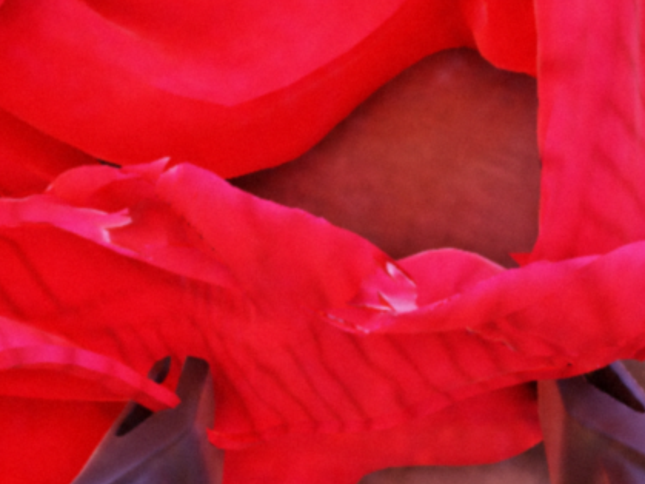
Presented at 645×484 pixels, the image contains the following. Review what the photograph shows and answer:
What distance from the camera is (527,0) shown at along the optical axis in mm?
85

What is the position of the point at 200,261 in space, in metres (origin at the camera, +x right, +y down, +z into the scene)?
(-0.012, 0.002, 0.077)

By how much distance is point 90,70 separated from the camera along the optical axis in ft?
0.276

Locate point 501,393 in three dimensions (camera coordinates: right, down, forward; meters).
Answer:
(0.020, 0.017, 0.088)

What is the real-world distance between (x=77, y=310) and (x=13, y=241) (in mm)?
11

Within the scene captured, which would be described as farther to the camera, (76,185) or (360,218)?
(360,218)

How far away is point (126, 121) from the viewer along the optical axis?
8.9 cm

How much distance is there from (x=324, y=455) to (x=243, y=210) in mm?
40

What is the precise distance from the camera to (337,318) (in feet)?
0.242

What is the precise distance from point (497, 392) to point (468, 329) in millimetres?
22

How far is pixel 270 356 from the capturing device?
0.083m

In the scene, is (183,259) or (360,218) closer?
(183,259)

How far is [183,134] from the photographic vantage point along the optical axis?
0.092 meters

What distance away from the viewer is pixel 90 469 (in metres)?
0.075

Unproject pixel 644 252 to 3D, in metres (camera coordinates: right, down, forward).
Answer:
(0.025, 0.001, 0.059)

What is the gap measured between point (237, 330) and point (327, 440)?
0.068 ft

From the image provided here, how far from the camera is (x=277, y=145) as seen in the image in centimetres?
10.3

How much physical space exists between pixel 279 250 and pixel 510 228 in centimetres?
4.3

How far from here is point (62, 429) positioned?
10.2 cm

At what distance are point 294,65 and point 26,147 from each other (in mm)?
44

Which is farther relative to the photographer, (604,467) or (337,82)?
(337,82)
